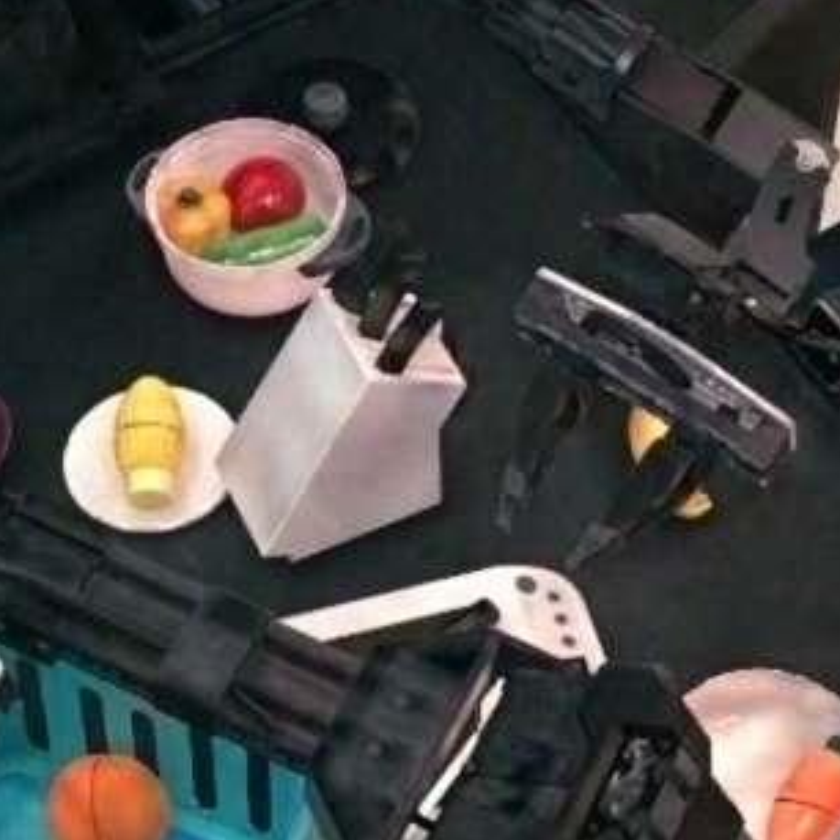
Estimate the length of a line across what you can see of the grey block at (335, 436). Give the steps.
True span ~ 11.9 cm
Opposite edges: (258, 390), (441, 499)
Span in pixels = sqrt((441 - 258)**2 + (499 - 390)**2) = 213 px
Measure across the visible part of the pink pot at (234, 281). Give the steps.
True span ~ 12.3 cm
Opposite edges: (202, 129), (304, 301)
Span in pixels = sqrt((304 - 202)**2 + (301 - 129)**2) = 200 px
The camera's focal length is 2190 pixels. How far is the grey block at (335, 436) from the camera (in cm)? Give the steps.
Depth = focal length * true span / span in pixels = 2190 * 11.9 / 213 = 122.4 cm
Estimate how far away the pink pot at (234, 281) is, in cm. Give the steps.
Depth = focal length * true span / span in pixels = 2190 * 12.3 / 200 = 134.7 cm
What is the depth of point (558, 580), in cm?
120.0
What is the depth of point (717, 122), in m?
1.129
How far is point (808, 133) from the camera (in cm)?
108.1
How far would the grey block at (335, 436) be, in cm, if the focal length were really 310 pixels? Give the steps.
Depth = focal length * true span / span in pixels = 310 * 11.9 / 213 = 17.3 cm
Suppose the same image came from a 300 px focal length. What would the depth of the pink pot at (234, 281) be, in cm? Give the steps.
Depth = focal length * true span / span in pixels = 300 * 12.3 / 200 = 18.4 cm
